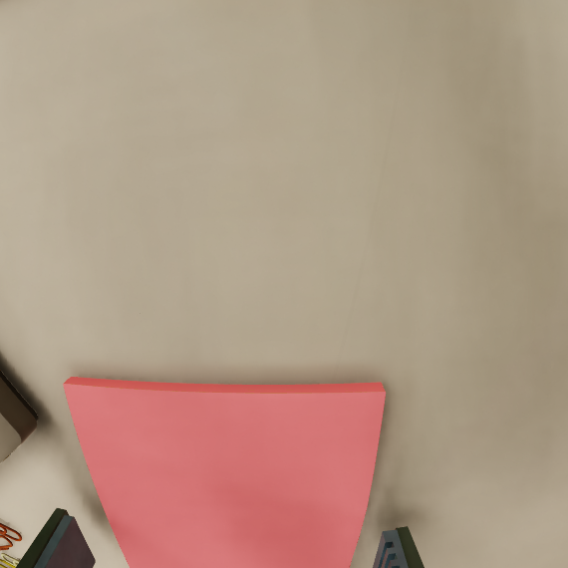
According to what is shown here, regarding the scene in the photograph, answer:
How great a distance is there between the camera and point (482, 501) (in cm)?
9.5

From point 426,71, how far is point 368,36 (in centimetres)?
1.4

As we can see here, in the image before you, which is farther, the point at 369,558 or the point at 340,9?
the point at 369,558

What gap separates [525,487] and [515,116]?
11.1cm

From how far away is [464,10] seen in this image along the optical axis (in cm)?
6.3

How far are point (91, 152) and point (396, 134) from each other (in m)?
0.063

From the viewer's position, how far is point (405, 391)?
0.084 metres

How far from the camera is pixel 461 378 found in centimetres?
8.4

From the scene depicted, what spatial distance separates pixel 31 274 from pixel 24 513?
3.75 inches

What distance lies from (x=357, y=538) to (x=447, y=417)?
1.78 inches

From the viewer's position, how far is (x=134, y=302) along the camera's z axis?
0.259 ft

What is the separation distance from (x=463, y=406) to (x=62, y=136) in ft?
0.376

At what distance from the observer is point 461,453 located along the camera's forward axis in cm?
9.0

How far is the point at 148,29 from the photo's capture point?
0.064m

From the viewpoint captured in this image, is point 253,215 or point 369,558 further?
point 369,558

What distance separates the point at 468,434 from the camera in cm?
8.8

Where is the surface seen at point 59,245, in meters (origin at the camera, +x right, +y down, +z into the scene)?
(-0.051, -0.009, 0.076)

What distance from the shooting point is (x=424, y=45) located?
0.215ft

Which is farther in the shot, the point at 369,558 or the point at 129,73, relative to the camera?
the point at 369,558

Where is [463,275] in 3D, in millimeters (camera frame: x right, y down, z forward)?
(40, -2, 78)

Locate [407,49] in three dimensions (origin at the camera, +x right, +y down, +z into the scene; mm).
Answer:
(25, -49, 66)
